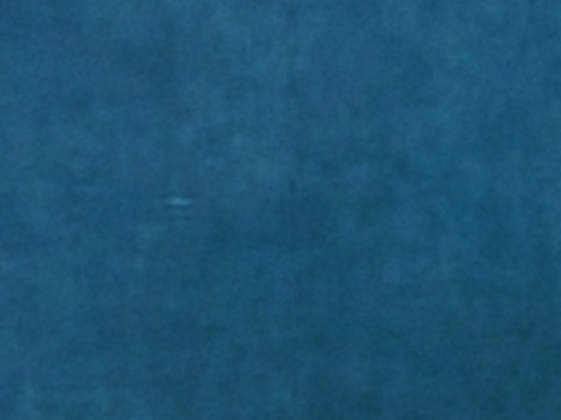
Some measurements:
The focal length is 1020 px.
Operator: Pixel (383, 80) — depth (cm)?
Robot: About 42.3 cm.
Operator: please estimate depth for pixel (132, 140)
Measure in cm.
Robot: The depth is 43.5 cm.
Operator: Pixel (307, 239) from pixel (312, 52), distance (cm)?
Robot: Approximately 7.9 cm.
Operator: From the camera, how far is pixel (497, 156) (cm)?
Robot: Close to 42.3 cm.
